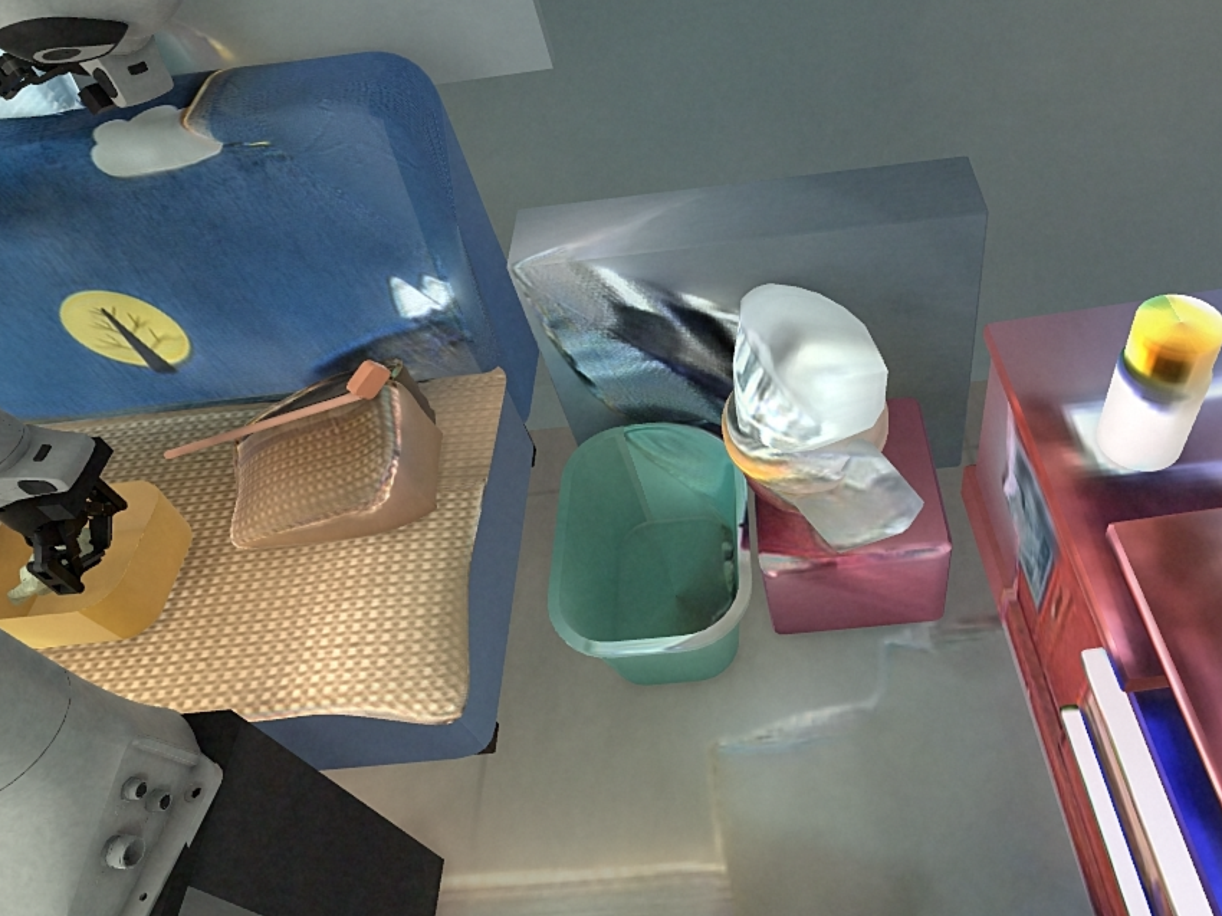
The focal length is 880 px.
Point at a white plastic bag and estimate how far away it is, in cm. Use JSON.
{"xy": [807, 357], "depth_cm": 107.8}
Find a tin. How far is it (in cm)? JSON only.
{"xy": [1150, 422], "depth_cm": 93.0}
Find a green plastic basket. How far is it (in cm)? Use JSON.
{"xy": [666, 578], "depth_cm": 144.7}
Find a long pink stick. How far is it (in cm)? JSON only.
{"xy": [367, 381], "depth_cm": 105.8}
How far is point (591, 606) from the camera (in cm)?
132.1
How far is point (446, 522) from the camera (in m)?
1.094
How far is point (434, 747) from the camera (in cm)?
105.3
